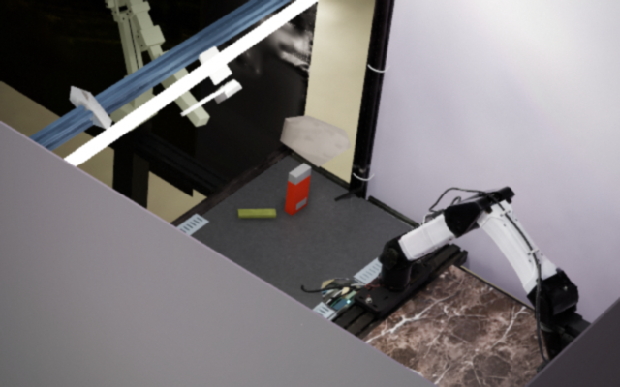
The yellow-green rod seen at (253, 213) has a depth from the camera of 4.53 m.
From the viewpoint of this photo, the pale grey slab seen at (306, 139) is 4.67 m away.
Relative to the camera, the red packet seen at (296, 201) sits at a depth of 4.54 m.
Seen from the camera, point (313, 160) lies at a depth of 4.68 m.
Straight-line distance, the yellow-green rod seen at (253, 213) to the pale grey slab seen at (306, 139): 0.25 m.
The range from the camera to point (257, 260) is 4.43 m.
